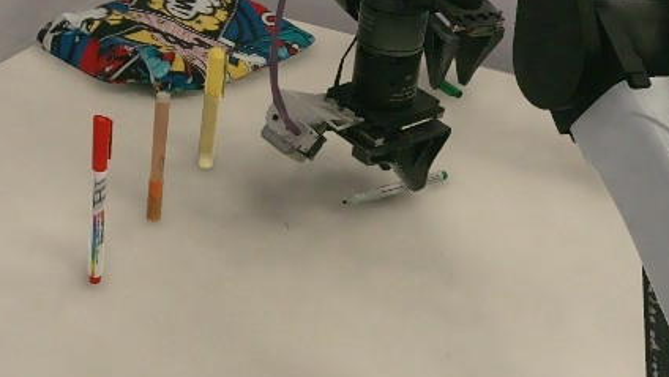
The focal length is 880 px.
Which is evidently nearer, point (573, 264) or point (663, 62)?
point (663, 62)

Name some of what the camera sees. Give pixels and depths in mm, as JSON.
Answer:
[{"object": "yellow highlighter pen", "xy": [205, 160], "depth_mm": 839}, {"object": "salmon pink pen", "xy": [158, 131], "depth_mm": 710}, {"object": "red pen cap", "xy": [103, 139], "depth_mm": 605}, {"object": "white pen", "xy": [374, 191], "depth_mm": 843}, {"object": "yellow highlighter cap", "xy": [212, 76], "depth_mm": 794}, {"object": "translucent orange pen cap", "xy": [152, 199], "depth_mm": 743}]

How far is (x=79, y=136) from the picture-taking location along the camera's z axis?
0.860 m

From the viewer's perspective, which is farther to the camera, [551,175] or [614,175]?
[551,175]

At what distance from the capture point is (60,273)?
67.4 centimetres

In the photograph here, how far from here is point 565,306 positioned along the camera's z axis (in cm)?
75.1

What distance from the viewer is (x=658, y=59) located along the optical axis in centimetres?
47.8

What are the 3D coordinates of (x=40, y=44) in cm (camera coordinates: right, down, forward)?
(-34.8, -17.0, 102.1)

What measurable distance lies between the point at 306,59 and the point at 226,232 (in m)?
0.423

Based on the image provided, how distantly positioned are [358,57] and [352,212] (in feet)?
0.503

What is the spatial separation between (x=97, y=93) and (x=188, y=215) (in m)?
0.251

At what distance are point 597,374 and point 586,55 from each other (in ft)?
1.029

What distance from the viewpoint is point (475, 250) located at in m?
0.803

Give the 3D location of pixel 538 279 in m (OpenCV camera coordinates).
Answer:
(0.177, 0.079, 0.779)

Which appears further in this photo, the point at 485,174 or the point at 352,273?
the point at 485,174

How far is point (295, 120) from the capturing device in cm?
72.8

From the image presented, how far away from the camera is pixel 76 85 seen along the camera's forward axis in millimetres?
954

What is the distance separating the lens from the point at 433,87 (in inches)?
42.59
